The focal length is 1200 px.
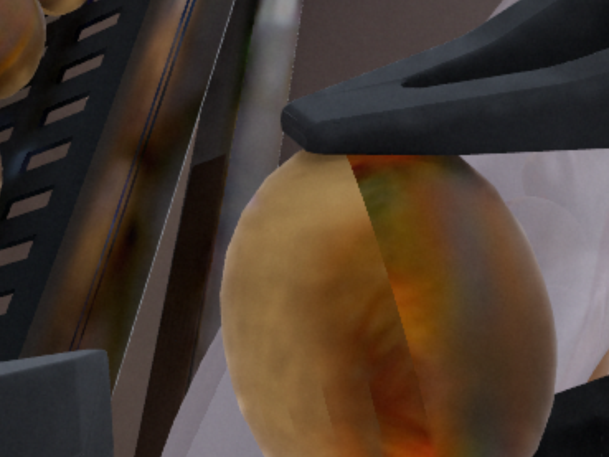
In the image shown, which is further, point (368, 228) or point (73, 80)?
point (73, 80)

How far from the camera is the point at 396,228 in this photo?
0.135 m

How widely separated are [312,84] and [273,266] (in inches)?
12.09

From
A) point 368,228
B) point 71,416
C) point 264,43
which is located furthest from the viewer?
point 264,43

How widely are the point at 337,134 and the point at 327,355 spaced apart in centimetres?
2.7

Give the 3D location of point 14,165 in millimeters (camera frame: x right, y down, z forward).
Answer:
(-92, -20, 382)

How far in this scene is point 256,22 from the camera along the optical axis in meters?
0.422

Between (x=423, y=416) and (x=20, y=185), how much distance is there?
0.262 meters

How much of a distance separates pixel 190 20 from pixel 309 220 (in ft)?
0.799

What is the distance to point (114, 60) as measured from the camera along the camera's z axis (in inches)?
14.94

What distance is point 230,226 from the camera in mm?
386

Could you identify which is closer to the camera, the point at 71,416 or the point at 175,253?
the point at 71,416

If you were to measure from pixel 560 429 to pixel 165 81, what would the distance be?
0.197 meters

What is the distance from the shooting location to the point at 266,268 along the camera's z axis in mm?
140

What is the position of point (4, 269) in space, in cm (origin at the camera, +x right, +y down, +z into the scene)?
(-8.7, 1.2, 34.8)

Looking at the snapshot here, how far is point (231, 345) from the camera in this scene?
148 mm

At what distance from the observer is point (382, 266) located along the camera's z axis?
0.435 ft

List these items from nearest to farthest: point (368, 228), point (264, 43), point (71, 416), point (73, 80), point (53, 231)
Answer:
point (71, 416) → point (368, 228) → point (53, 231) → point (73, 80) → point (264, 43)

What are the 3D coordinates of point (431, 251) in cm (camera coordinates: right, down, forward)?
(1.4, 0.3, 13.4)

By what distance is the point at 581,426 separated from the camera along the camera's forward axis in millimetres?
197

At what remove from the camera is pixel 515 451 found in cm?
14.3
